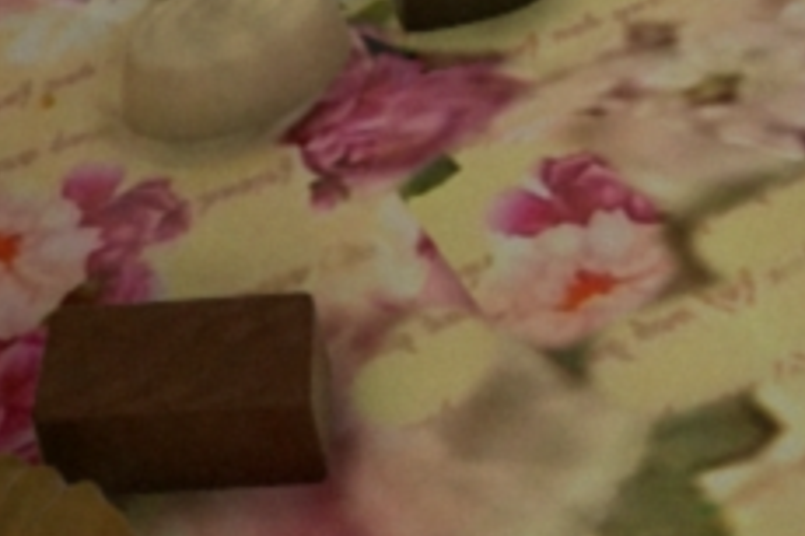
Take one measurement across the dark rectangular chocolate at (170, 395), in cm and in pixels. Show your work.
True size ≈ 3.8 cm
Opposite edges: (31, 403), (331, 386)
Apparent size = √((331 - 31)² + (403 - 386)²) = 300 px
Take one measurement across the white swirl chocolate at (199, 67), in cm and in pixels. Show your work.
True size ≈ 3.8 cm
Opposite edges: (119, 108), (335, 0)
Apparent size = √((335 - 119)² + (108 - 0)²) = 241 px
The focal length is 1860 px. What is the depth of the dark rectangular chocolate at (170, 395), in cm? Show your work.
Distance from the camera = focal length · true size / apparent size = 1860 · 3.8 / 300 = 23.6 cm
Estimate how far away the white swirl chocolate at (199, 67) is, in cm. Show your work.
Distance from the camera = focal length · true size / apparent size = 1860 · 3.8 / 241 = 29.3 cm
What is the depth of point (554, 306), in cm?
25.0
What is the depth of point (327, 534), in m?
0.226
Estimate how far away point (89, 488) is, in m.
0.218
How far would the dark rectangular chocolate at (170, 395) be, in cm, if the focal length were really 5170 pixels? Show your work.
Distance from the camera = focal length · true size / apparent size = 5170 · 3.8 / 300 = 65.5 cm
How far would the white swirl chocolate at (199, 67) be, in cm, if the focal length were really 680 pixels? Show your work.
Distance from the camera = focal length · true size / apparent size = 680 · 3.8 / 241 = 10.7 cm
